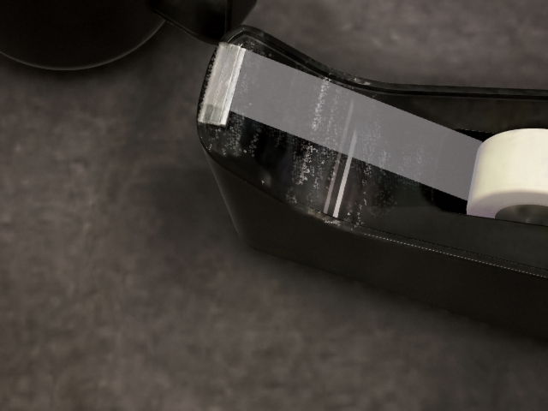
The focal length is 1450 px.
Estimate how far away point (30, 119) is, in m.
0.456
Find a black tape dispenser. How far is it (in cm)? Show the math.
Pixel: (377, 189)
Edges: (359, 282), (402, 84)
Size in the image = sqrt((402 - 359)**2 + (282 - 84)**2) = 203 px
True size ~ 6.1 cm
Depth = focal length * true size / size in the image = 1450 * 6.1 / 203 = 43.6 cm
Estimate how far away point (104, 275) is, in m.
0.432
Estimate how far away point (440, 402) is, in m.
0.424
